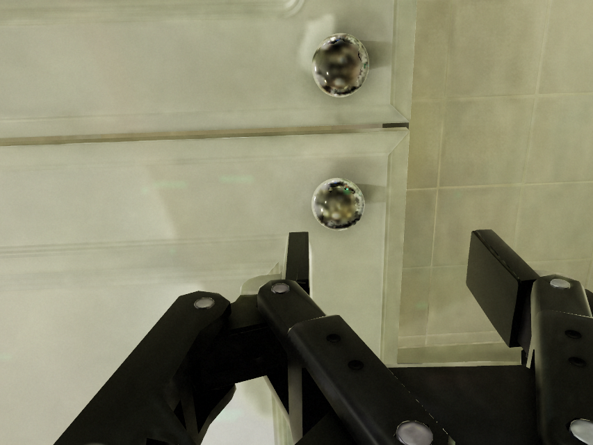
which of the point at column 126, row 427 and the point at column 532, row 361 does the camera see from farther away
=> The point at column 532, row 361.
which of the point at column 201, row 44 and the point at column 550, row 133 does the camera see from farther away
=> The point at column 550, row 133.
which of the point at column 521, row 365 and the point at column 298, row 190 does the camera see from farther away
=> The point at column 298, row 190.
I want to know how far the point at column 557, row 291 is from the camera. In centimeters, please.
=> Around 11.8 cm.
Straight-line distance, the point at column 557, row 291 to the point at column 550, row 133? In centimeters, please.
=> Around 55.4 cm.
